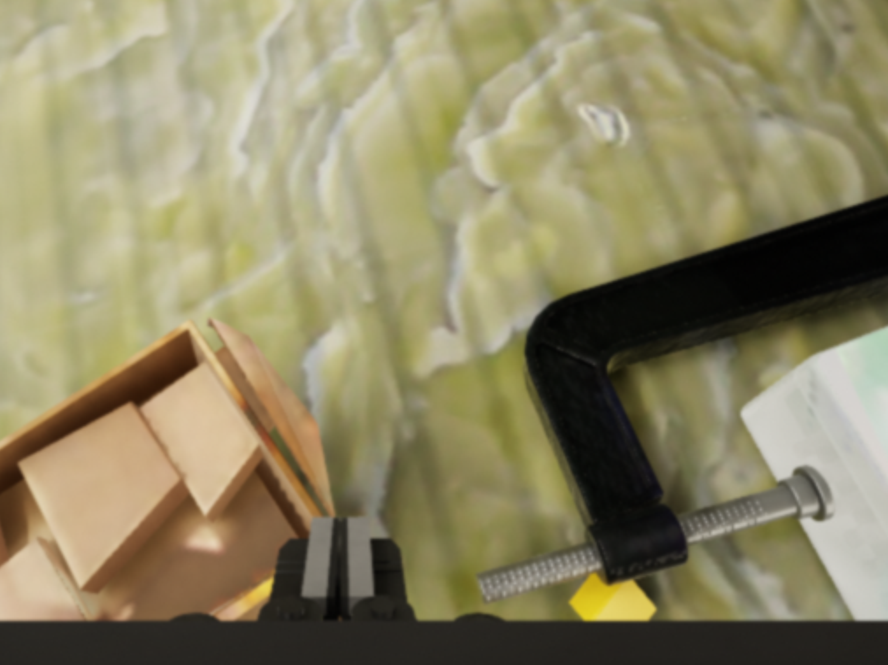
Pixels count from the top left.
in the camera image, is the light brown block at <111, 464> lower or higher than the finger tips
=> higher
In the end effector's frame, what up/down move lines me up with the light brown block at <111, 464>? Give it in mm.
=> down 17
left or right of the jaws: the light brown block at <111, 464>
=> left
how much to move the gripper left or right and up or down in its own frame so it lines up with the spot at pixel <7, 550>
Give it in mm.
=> left 120, down 51
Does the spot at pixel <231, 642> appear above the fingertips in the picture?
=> no
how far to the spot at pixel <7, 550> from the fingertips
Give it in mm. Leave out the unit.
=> 165
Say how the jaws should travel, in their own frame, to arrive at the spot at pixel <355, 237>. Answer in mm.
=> right 4, up 34, forward 276
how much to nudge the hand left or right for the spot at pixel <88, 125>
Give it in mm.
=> left 149
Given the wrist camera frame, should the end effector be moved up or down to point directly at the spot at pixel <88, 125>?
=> up
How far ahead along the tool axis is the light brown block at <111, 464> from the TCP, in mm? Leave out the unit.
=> 98
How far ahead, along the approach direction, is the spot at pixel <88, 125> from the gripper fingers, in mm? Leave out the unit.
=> 325
